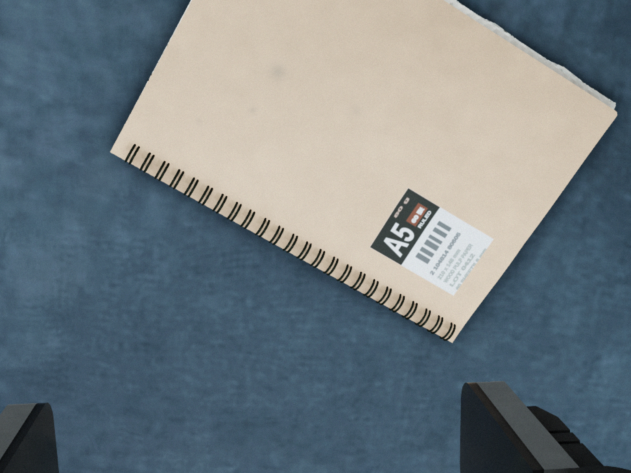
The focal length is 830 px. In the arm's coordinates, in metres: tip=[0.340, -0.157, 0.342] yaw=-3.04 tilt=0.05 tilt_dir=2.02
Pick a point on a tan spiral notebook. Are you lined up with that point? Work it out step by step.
Tan spiral notebook: at (431, 182)
Where the gripper would land: (239, 181)
Error right in the picture ≈ 0.100 m
Error up in the picture ≈ -0.004 m
Picture right, in the arm's axes = (cos(yaw), sin(yaw)) = (cos(-3.04), sin(-3.04)) = (-0.995, -0.101)
Picture up, in the arm's axes = (-sin(yaw), cos(yaw)) = (0.101, -0.995)
Move = error right * picture right + error up * picture up = 0.100 * (-0.995, -0.101) + (-0.004) * (0.101, -0.995) = (-0.100, -0.006) m
Goal = tip + move = (0.340, -0.157) + (-0.100, -0.006) = (0.240, -0.163) m
Length of the move = sqrt((-0.100)^2 + (-0.006)^2) = 0.100 m
Lined up (within 0.02 m)? 0.100 >= 0.02, so no
